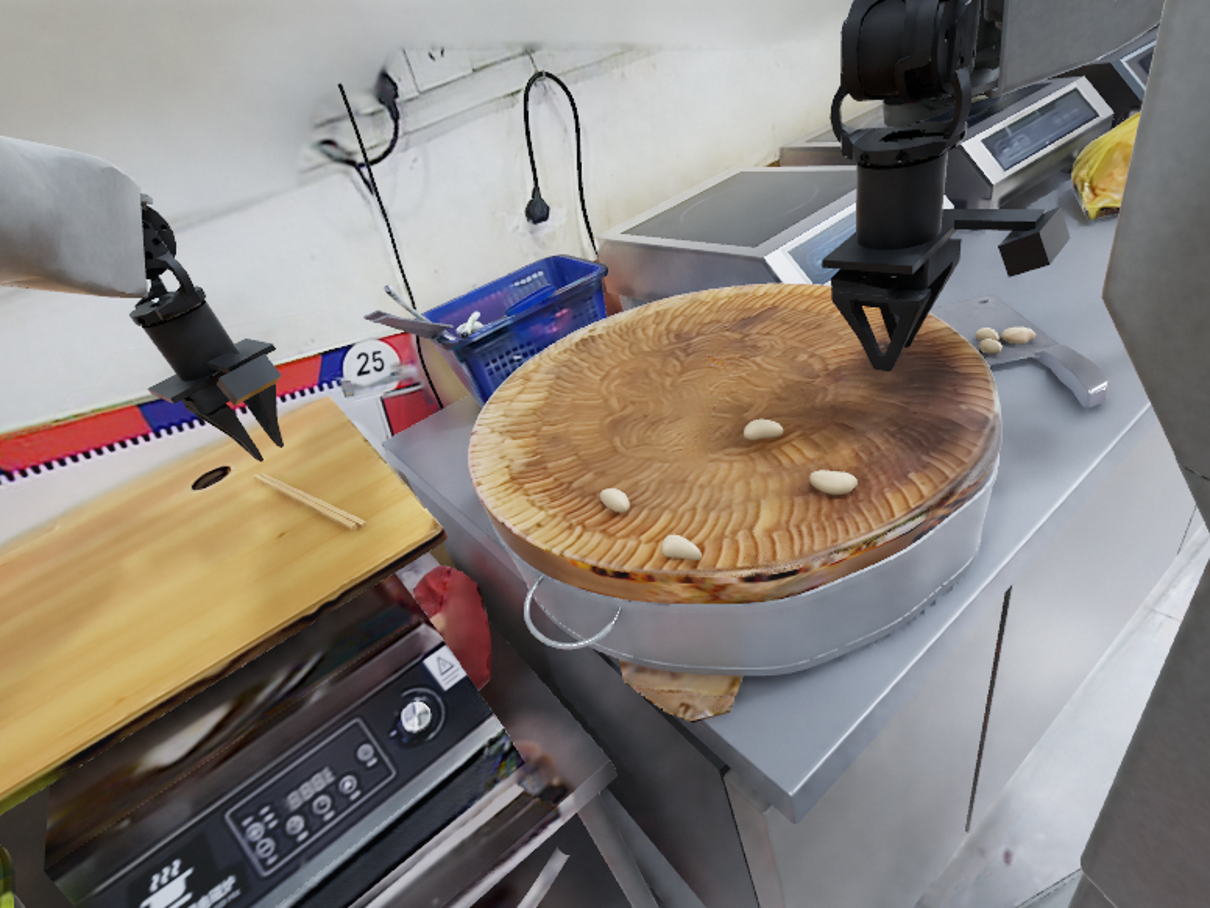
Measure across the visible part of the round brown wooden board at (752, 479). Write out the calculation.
Physical span ≈ 42.0 cm
Edges: (471, 479), (995, 479)
Span in pixels = 995 - 471 = 524 px
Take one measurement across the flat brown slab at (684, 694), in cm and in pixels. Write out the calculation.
Physical span ≈ 8.6 cm
Edges: (630, 687), (734, 701)
Span in pixels = √((734 - 630)² + (701 - 687)²) = 105 px
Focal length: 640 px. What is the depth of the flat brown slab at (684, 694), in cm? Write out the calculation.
Depth = focal length × physical span / span in pixels = 640 × 8.6 / 105 = 52.4 cm
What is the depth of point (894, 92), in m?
0.408
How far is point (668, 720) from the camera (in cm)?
54.6
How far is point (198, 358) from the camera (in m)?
0.579
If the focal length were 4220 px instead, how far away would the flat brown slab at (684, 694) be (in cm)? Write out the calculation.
Depth = focal length × physical span / span in pixels = 4220 × 8.6 / 105 = 345.6 cm
